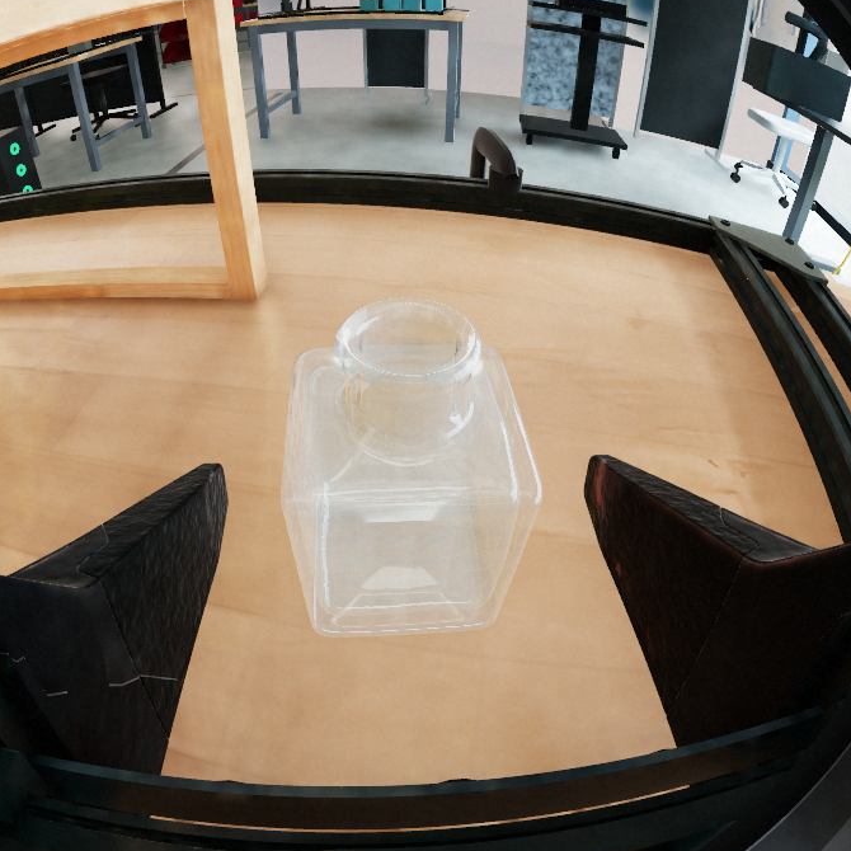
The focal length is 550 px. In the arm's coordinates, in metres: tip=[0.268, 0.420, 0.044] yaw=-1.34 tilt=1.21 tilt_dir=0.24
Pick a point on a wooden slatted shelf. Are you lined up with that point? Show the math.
Wooden slatted shelf: at (76, 0)
Going straight down, the gripper lands at: (402, 591)
Offset right in the picture ≈ -0.080 m
Offset up in the picture ≈ 0.077 m
Picture right, in the arm's axes = (cos(yaw), sin(yaw)) = (cos(-1.34), sin(-1.34)) = (0.229, -0.973)
Picture up, in the arm's axes = (-sin(yaw), cos(yaw)) = (0.973, 0.229)
Move = offset right × picture right + offset up × picture up = -0.080 × (0.229, -0.973) + 0.077 × (0.973, 0.229) = (0.057, 0.095) m
Goal = tip + move = (0.268, 0.420) + (0.057, 0.095) = (0.325, 0.515) m
Length of the move = √(0.057² + 0.095²) = 0.111 m
Lined up (within 0.02 m)? 0.111 ≥ 0.02, so no
